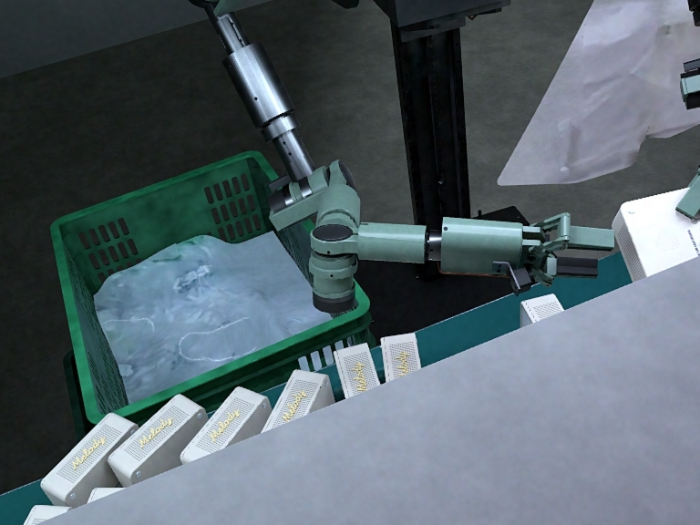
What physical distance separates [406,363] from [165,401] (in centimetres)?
38.3

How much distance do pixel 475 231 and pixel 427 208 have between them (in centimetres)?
100.8

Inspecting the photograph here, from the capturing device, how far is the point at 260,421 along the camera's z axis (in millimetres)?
1059

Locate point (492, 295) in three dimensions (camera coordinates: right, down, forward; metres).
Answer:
(0.356, 0.083, 1.825)

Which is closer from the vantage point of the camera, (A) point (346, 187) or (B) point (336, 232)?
(B) point (336, 232)

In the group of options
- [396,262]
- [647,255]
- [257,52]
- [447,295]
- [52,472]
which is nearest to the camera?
[647,255]

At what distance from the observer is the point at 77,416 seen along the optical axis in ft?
5.217

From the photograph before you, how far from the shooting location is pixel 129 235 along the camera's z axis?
5.416ft

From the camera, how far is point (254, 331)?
5.101 feet

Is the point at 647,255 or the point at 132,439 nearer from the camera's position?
the point at 647,255

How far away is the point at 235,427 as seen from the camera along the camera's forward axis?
3.346ft

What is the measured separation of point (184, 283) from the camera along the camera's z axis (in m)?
1.626

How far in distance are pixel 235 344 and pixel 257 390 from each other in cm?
35.9

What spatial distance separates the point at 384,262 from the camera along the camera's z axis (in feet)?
6.521

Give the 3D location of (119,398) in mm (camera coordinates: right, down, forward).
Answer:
(-460, 272, 1460)

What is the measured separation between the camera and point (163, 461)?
103.1 centimetres

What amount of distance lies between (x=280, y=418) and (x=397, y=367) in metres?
0.183
